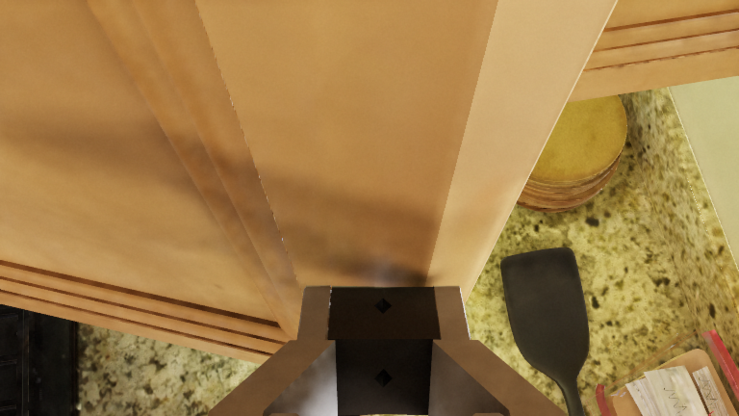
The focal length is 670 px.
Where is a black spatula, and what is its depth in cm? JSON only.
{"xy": [547, 310], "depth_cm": 81.2}
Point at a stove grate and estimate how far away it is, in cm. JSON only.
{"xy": [23, 332], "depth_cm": 76.3}
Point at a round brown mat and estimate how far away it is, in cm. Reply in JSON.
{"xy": [546, 199], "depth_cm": 82.7}
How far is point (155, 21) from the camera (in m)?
0.072
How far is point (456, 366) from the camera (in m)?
0.105
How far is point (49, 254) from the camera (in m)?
0.232
